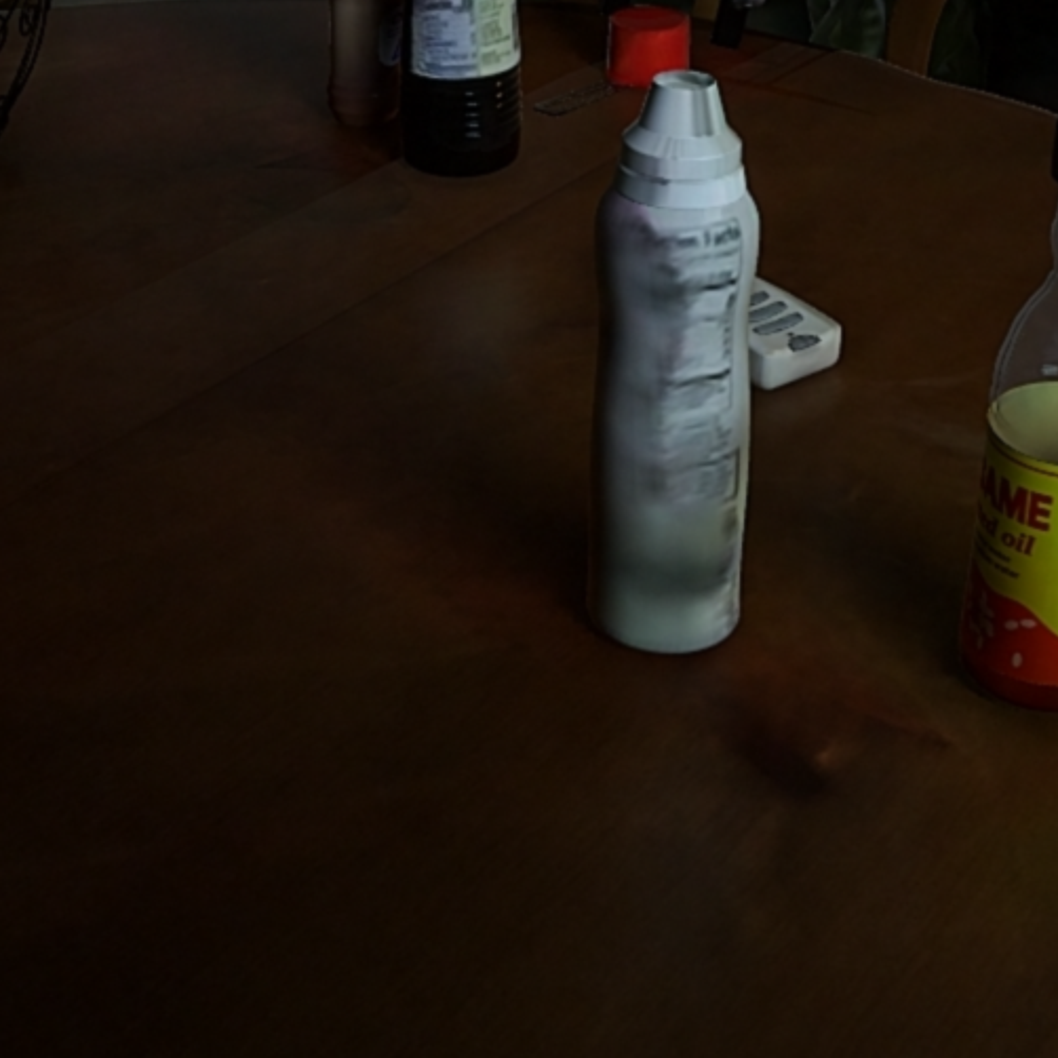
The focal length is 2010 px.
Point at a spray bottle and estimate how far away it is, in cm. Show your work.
Location: (658, 403)
Edge pixels: (667, 653), (678, 69)
Size in pixels = sqrt((678 - 667)^2 + (653 - 69)^2) = 584 px
Physical size ≈ 20.6 cm
Distance = focal length * physical size / size in pixels = 2010 * 20.6 / 584 = 70.9 cm
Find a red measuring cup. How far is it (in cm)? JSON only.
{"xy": [637, 30], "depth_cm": 121.4}
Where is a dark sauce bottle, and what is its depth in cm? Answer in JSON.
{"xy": [481, 104], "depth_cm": 107.8}
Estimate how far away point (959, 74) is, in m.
2.068
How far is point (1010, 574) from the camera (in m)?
0.665
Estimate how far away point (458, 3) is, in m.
1.053
